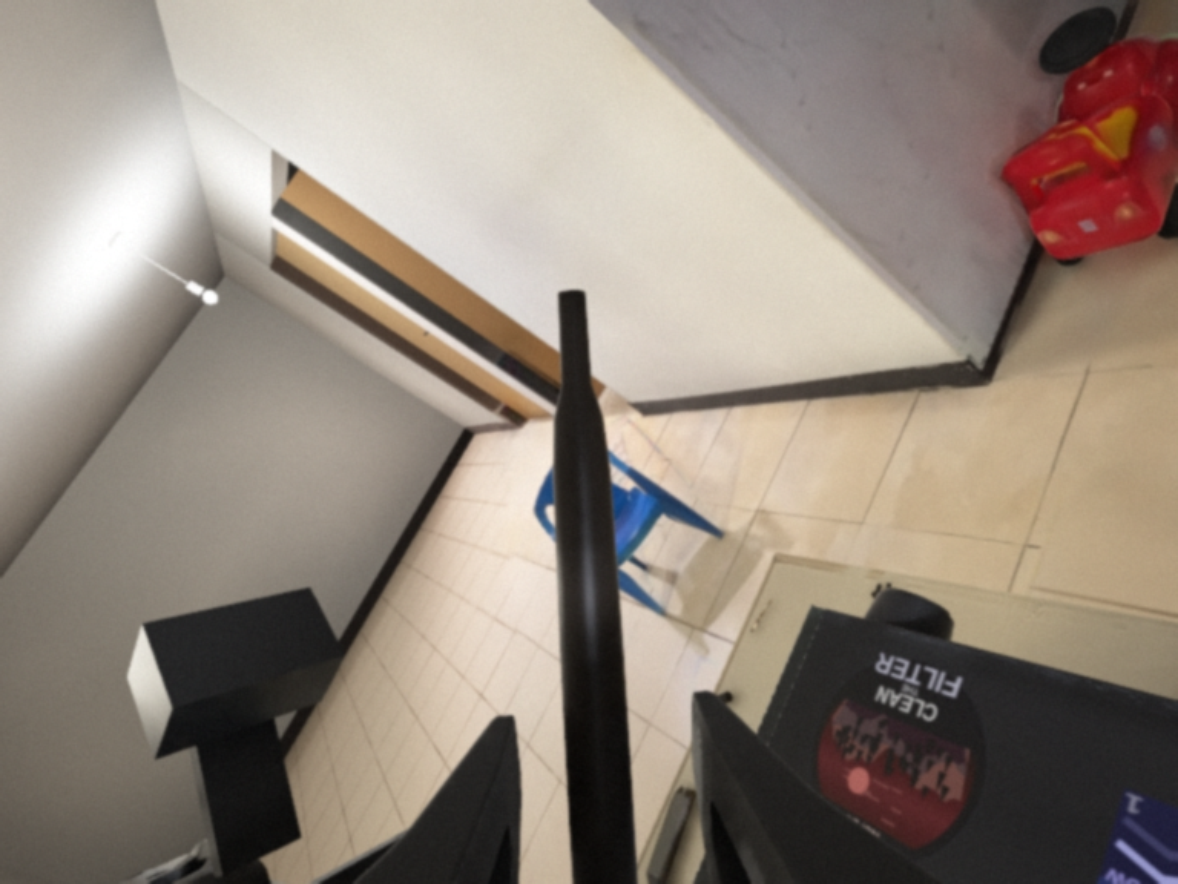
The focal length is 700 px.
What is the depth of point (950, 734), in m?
0.263
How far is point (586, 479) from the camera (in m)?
0.096
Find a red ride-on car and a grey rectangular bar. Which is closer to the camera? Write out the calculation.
Red ride-on car: pixel (1100, 163), depth ≈ 149.8 cm
Grey rectangular bar: pixel (677, 820), depth ≈ 61.2 cm
Compare the depths: 61.2 < 149.8
Answer: grey rectangular bar
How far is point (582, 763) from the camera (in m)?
0.097
